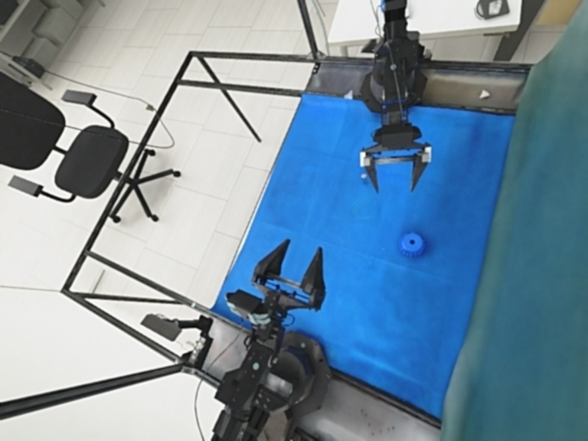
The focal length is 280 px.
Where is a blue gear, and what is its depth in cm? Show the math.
Position in the image: (416, 240)
Edge pixels: (400, 238), (423, 249)
Size in the image = √((423 − 400)² + (249 − 238)²) = 25 px
True size ≈ 6.7 cm
Depth = focal length × true size ÷ size in the image = 280 × 6.7 ÷ 25 = 75.0 cm
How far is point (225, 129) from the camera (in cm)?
216.9
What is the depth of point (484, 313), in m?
0.680
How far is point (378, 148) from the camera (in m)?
0.640
